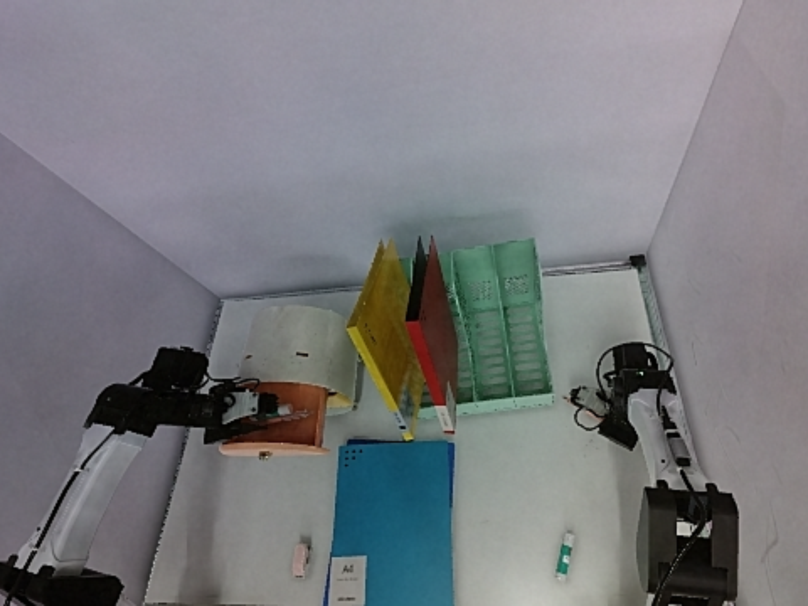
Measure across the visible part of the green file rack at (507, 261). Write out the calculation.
Real size: about 35.1 cm
Edge pixels: (487, 244), (507, 410)
Size in the image = sqrt((507 - 487)^2 + (410 - 244)^2) = 167 px
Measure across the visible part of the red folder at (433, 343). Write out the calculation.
Real size: about 33.5 cm
Edge pixels: (415, 261), (454, 431)
Size in the image = sqrt((454 - 415)^2 + (431 - 261)^2) = 174 px
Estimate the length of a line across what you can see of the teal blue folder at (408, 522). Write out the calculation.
Real size: about 23.8 cm
Edge pixels: (333, 522), (450, 522)
Size in the image = 450 - 333 = 117 px
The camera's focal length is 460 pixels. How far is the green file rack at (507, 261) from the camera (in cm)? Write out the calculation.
Depth = focal length * real size / size in the image = 460 * 35.1 / 167 = 96.7 cm
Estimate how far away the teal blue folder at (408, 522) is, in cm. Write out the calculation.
Depth = focal length * real size / size in the image = 460 * 23.8 / 117 = 93.6 cm
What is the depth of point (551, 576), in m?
0.848
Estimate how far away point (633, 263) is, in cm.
111.0
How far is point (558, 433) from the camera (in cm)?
96.1
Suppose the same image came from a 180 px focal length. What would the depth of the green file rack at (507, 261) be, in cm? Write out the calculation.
Depth = focal length * real size / size in the image = 180 * 35.1 / 167 = 37.8 cm
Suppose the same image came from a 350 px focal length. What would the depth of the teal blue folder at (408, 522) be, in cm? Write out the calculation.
Depth = focal length * real size / size in the image = 350 * 23.8 / 117 = 71.2 cm
